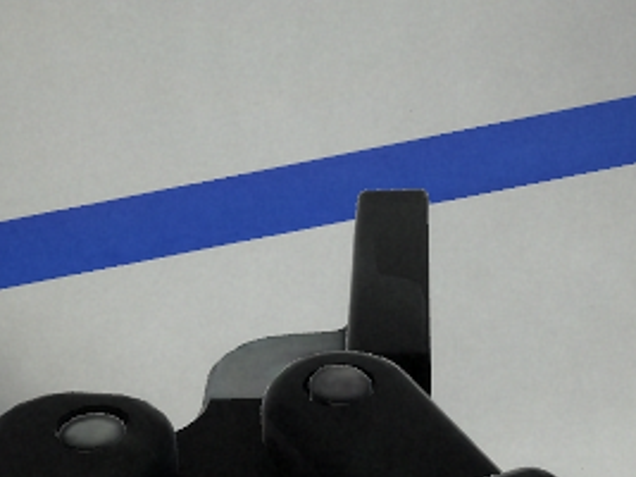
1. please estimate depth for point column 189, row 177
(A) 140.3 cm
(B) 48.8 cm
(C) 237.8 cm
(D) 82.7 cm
(B)
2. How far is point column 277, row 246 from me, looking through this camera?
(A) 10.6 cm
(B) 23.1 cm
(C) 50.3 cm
(C)
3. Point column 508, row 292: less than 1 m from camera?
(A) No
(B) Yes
(B)
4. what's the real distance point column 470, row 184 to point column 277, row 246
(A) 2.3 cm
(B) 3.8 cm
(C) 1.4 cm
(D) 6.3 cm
(D)
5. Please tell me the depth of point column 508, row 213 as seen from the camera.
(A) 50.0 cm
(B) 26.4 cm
(A)
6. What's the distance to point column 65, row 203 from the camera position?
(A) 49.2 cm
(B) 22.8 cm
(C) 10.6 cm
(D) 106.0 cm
(A)
